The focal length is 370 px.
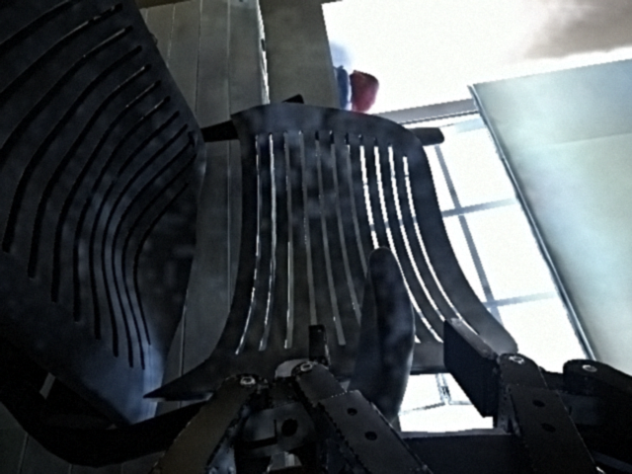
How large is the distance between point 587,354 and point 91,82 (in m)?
1.205

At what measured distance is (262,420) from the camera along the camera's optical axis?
0.345ft

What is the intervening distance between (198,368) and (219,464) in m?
0.268

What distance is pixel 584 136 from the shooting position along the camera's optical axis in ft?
4.162

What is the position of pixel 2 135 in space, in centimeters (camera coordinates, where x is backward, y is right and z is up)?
(-28.1, -24.1, 7.8)

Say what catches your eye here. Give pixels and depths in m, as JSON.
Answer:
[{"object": "red cap", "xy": [361, 102], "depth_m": 1.241}, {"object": "black office chair", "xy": [62, 228], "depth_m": 0.334}]

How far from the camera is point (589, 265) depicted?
1.061 m

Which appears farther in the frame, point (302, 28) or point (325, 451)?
point (302, 28)

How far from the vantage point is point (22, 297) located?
0.793ft

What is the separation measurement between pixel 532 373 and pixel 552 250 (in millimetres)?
1177

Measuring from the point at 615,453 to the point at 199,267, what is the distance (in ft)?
1.935

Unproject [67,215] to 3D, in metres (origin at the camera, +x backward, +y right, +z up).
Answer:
(-0.348, -0.237, 0.020)

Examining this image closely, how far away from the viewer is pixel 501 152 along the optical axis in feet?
4.171

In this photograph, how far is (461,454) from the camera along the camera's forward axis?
0.081m

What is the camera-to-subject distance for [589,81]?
54.40 inches

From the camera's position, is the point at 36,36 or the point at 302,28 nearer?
the point at 36,36

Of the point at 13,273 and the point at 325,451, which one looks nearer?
the point at 325,451

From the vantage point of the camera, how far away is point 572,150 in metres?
1.248
